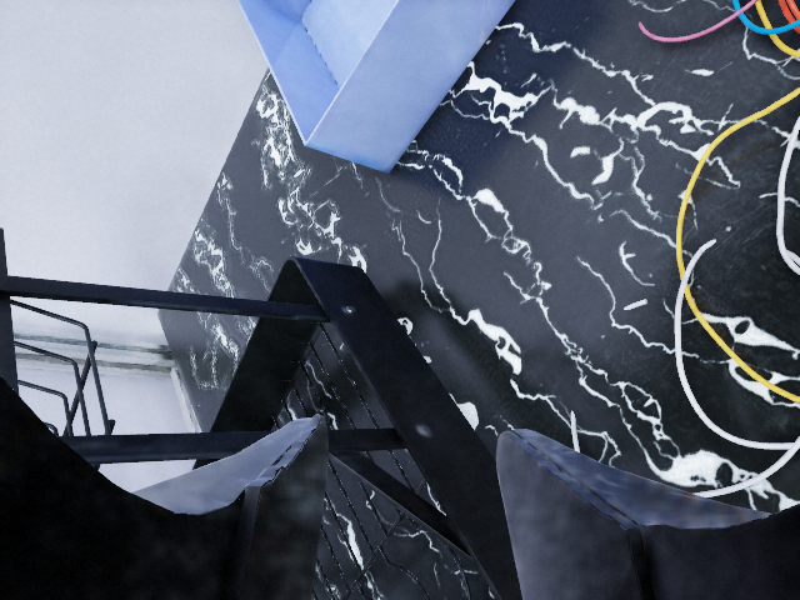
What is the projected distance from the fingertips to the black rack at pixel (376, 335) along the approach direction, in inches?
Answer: 7.9 inches
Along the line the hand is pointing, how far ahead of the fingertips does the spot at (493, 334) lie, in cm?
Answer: 19.9 centimeters
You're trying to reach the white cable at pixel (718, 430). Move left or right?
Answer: right
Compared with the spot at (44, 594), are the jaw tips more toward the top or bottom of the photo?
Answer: top
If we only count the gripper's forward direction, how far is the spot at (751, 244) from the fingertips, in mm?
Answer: 151 millimeters
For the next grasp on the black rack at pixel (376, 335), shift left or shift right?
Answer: left
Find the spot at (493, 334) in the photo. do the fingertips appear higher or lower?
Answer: lower
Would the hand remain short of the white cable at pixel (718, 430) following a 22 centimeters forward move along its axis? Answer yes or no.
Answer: no
